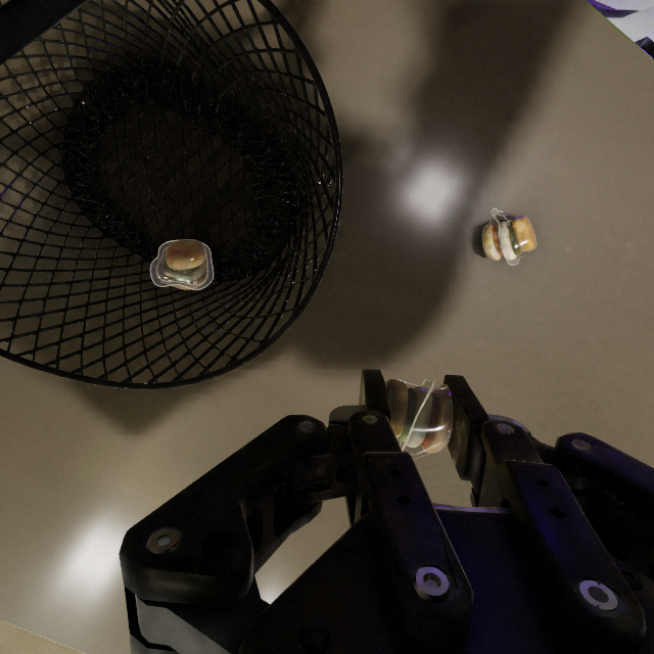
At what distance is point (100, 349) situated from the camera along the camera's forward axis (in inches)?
12.02

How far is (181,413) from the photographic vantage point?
322 mm

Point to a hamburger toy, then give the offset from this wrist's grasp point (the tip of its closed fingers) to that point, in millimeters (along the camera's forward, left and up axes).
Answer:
(507,230), offset (86, -76, 85)

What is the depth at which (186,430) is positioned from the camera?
32.7 cm

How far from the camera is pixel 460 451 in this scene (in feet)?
0.453

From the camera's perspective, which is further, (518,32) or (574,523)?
(518,32)

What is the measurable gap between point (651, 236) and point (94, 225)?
0.366m

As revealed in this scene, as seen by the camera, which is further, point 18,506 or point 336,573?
point 18,506

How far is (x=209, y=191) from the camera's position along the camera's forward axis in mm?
271

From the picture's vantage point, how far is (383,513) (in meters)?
0.080

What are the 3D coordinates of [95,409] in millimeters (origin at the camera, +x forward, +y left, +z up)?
(321, 175, -62)

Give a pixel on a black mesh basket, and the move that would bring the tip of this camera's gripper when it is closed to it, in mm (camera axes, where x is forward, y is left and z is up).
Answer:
(307, 58), offset (-17, 40, 123)

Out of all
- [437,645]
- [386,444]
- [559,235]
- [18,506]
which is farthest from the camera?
[18,506]

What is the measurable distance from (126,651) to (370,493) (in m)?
0.464

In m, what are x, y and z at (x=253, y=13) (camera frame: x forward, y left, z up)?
(0.157, 0.027, 0.116)

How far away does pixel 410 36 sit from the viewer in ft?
0.801

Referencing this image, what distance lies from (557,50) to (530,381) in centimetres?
21.3

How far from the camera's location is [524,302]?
0.295m

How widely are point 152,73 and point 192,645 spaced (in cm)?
28.2
